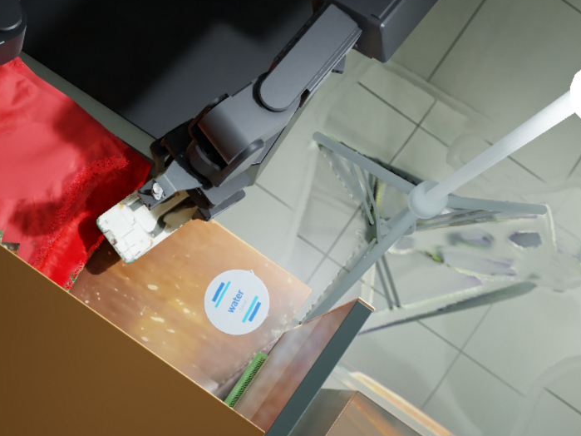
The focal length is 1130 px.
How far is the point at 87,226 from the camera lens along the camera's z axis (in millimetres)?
1465

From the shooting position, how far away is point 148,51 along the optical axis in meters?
1.83

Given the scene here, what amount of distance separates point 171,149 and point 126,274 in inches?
8.74

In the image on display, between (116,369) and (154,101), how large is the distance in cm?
103.3

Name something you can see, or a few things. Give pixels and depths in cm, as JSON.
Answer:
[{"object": "green comb", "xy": [228, 399], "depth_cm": 146.4}]

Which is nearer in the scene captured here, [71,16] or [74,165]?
[74,165]

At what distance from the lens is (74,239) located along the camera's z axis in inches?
57.37

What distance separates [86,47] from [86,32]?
25mm

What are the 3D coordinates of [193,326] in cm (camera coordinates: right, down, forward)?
(-12.7, 14.2, 148.4)

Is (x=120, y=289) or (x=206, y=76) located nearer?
(x=120, y=289)

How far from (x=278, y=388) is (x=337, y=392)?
68.4cm

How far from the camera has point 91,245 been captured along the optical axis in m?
1.47

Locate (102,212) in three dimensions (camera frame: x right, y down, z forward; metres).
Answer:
(-0.244, -0.007, 1.474)

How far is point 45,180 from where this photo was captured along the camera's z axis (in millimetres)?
1465

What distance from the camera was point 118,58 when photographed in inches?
71.95

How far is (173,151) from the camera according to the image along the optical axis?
1344mm

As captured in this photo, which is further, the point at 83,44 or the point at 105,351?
the point at 83,44

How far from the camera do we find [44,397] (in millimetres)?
831
